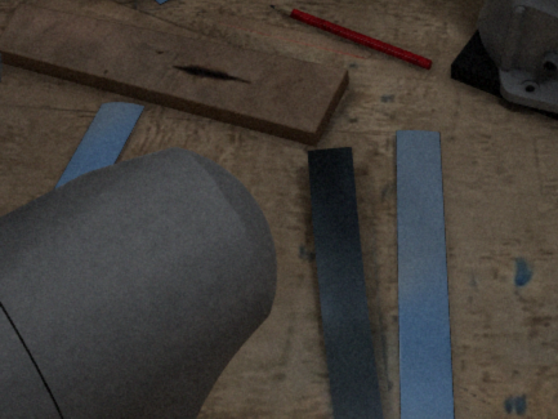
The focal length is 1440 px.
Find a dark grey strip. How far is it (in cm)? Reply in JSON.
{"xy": [325, 187], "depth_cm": 111.8}
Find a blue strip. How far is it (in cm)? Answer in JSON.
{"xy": [424, 232], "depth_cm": 111.5}
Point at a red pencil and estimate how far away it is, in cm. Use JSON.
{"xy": [303, 16], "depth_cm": 126.9}
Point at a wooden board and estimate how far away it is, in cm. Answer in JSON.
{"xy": [143, 74], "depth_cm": 121.3}
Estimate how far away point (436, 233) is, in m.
1.11
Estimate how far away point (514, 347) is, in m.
1.05
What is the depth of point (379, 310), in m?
1.07
